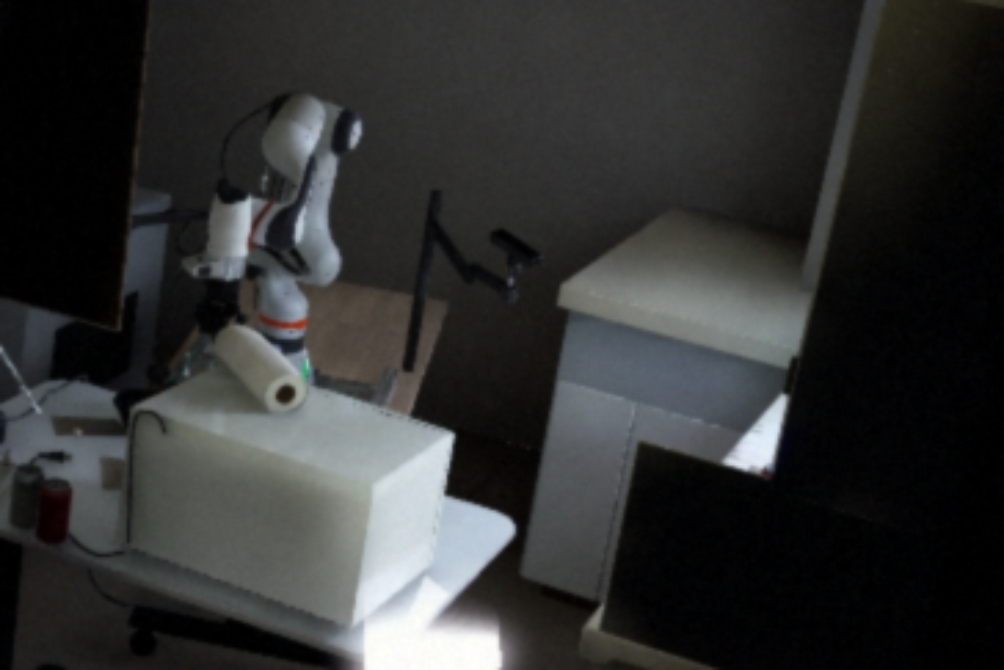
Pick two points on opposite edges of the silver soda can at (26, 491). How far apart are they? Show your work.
Real size ≈ 13.3 cm
Edge pixels: (23, 529), (29, 463)
Size in pixels = √((29 - 23)² + (529 - 463)²) = 66 px
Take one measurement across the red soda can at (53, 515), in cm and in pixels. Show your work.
Real size ≈ 13.7 cm
Edge pixels: (53, 476), (53, 545)
Size in pixels = 545 - 476 = 69 px
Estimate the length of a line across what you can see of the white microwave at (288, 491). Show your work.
Real size ≈ 65.4 cm
Edge pixels: (127, 438), (435, 541)
Size in pixels = √((435 - 127)² + (541 - 438)²) = 325 px
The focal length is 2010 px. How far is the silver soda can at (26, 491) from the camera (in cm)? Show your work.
Depth = focal length · real size / size in pixels = 2010 · 13.3 / 66 = 405.0 cm
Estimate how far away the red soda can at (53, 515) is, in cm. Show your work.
Depth = focal length · real size / size in pixels = 2010 · 13.7 / 69 = 399.1 cm
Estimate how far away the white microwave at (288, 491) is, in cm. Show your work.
Depth = focal length · real size / size in pixels = 2010 · 65.4 / 325 = 404.5 cm
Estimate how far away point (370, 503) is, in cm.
370.7
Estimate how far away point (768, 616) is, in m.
3.381
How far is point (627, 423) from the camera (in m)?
5.462
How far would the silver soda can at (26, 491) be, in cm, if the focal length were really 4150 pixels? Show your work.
Depth = focal length · real size / size in pixels = 4150 · 13.3 / 66 = 836.3 cm
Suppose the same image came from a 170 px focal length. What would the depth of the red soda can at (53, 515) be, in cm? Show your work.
Depth = focal length · real size / size in pixels = 170 · 13.7 / 69 = 33.8 cm
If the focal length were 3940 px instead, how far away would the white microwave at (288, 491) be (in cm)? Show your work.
Depth = focal length · real size / size in pixels = 3940 · 65.4 / 325 = 792.8 cm
